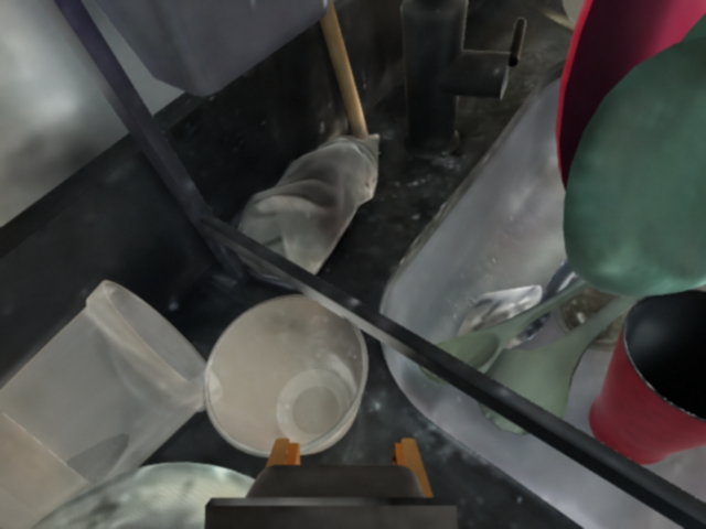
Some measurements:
[INFO] up-down alignment to the thin dark rod, tool frame (millimeters): up 149
[INFO] sideways and up-down gripper shift to the grey cloth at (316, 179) (millimeters): left 24, then up 67
[INFO] in-plane offset from the gripper axis to the wooden stick (millimeters): right 8, then up 106
[INFO] finger alignment to the black faucet at (431, 94) (millimeters): right 62, then up 126
[INFO] fingertip plane to the grey cloth (millimeters): 195
